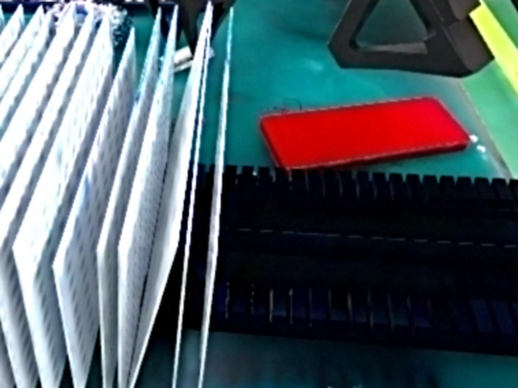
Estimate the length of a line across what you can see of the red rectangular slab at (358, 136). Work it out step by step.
True size ≈ 17.4 cm
Endpoints: (267, 147), (460, 124)
Size in pixels = √((460 − 267)² + (147 − 124)²) = 194 px
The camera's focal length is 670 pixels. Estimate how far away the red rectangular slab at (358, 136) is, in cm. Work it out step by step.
Depth = focal length × true size / size in pixels = 670 × 17.4 / 194 = 60.1 cm
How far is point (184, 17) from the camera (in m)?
0.660
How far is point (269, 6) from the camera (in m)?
0.837
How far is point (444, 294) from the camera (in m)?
0.449
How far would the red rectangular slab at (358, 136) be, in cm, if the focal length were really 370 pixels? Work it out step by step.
Depth = focal length × true size / size in pixels = 370 × 17.4 / 194 = 33.2 cm
